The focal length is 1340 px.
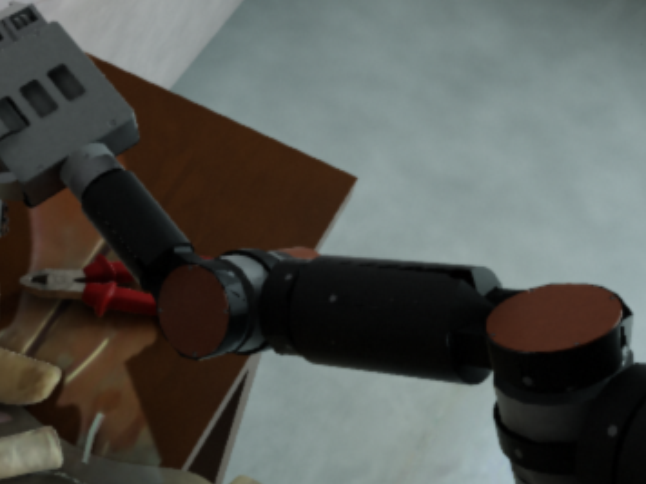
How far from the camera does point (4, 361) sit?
3.371 feet

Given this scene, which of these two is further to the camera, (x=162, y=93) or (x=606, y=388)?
(x=162, y=93)

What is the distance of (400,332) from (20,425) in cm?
33.2

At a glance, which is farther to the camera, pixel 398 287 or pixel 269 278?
pixel 269 278

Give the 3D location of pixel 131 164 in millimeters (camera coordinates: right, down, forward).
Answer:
(-175, -71, 1222)

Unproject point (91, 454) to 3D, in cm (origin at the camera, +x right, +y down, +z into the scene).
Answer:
(-17.4, 16.0, 101.5)

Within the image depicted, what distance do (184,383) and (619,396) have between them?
410 mm

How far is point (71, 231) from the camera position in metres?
1.16

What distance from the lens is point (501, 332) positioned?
0.82 metres

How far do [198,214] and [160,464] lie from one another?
0.855 feet

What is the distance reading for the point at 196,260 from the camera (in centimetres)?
93.6

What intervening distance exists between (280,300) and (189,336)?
0.229 ft

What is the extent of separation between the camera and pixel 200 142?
1259mm

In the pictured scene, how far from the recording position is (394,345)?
2.822 feet

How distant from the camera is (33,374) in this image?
1025mm

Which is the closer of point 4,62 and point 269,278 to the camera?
point 269,278

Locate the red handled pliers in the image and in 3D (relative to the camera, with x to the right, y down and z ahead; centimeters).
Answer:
[102,281], at (-18.3, 3.3, 111.1)

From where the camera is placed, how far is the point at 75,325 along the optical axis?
1093mm
